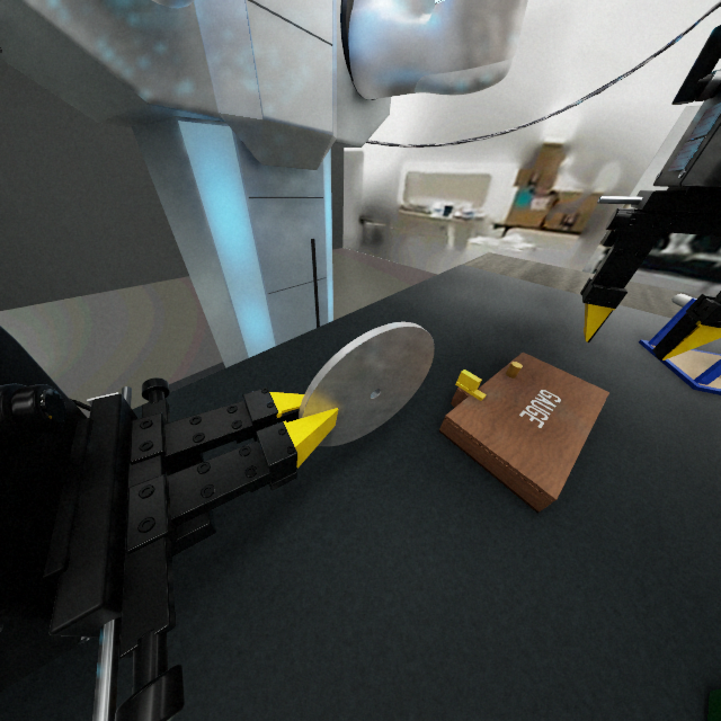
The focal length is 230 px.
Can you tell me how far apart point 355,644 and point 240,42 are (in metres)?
0.627

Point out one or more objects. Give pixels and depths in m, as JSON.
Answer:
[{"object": "brown box", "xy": [506, 420], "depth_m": 0.262}]

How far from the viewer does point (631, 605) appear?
0.172 metres

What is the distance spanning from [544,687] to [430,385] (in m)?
0.262

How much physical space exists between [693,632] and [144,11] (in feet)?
2.453

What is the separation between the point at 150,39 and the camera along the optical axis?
264mm

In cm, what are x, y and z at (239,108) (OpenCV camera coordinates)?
(-17.3, -36.0, 33.1)

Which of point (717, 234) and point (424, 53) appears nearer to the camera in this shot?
point (717, 234)

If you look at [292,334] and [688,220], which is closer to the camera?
[688,220]

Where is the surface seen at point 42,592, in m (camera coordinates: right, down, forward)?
(-0.088, 0.064, 0.064)

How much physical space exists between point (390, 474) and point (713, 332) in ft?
0.879

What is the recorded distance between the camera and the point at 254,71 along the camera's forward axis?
1.024 feet

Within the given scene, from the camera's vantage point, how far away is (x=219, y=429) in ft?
0.398

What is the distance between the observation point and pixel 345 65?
0.425 m

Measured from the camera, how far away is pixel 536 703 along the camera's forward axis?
0.136 m

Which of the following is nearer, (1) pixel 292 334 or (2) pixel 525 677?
(2) pixel 525 677

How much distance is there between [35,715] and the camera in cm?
12.4

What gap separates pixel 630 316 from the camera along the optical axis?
1.962 feet
